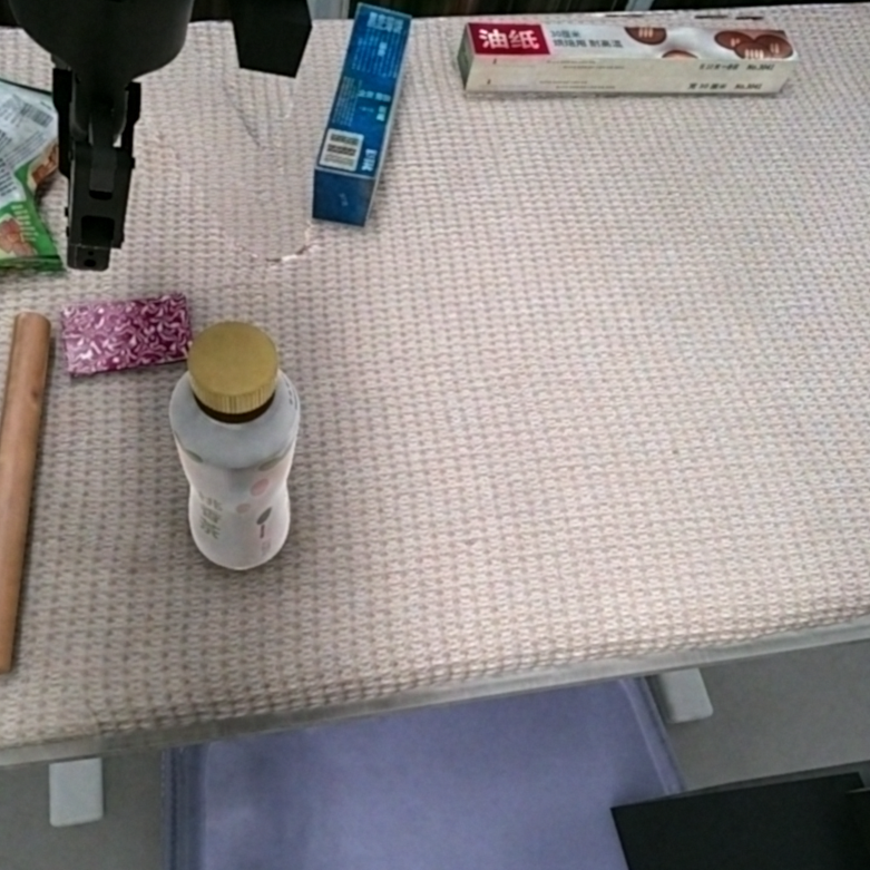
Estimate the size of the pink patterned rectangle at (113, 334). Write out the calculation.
Actual size ≈ 8.7 cm
Opposite edges: (62, 340), (189, 327)
Size in the image = √((189 - 62)² + (340 - 327)²) = 128 px
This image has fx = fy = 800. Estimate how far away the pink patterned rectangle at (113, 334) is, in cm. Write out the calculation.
Depth = focal length × actual size / size in the image = 800 × 8.7 / 128 = 54.4 cm
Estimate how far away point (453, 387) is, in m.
0.58
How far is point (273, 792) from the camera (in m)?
0.81
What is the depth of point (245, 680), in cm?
47.7
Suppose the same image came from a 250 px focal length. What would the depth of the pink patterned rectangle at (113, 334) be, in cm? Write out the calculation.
Depth = focal length × actual size / size in the image = 250 × 8.7 / 128 = 17.0 cm
